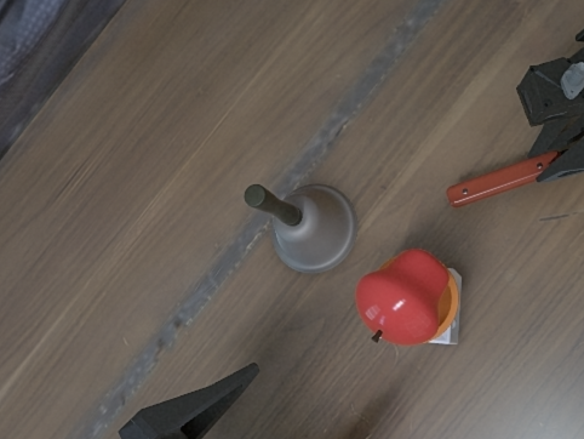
Input: From this photo, how wide is the red fruit? (in cm) Tell me briefly.
Output: 6.0 centimetres
Input: What's the spatial distance between the fork located at (513, 174) and the handbell located at (313, 243)? (in cm) Tell me briefly.
Output: Somewhere around 16.2 centimetres.
